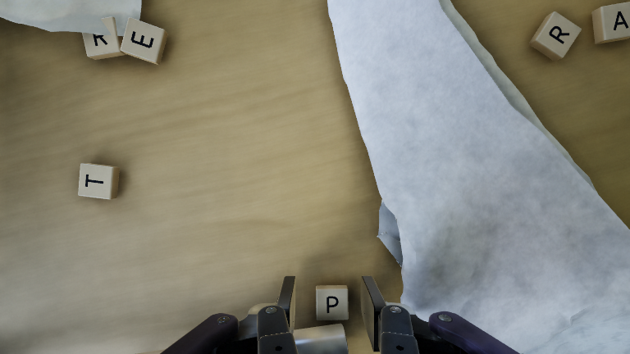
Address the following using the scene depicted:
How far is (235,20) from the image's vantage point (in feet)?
0.523

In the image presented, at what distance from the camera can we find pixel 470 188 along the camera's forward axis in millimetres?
132

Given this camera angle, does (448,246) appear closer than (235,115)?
Yes

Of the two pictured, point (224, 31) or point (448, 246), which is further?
point (224, 31)

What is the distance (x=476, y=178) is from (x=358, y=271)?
8.5cm

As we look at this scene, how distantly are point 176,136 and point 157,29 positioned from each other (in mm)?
59

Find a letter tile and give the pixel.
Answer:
(335, 307)

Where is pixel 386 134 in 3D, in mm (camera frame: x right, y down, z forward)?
(37, -22, 143)

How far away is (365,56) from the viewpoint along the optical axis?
0.470 ft

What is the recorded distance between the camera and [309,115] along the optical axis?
0.534ft

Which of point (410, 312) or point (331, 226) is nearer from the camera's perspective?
point (410, 312)

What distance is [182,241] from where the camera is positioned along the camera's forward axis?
0.167 meters

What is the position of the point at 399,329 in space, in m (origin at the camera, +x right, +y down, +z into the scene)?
(0.032, 0.057, 0.102)

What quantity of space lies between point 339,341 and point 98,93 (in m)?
0.198

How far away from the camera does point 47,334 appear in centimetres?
17.0

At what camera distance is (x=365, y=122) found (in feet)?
0.484

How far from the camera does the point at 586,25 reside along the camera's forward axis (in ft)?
0.527

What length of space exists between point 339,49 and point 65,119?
165 millimetres
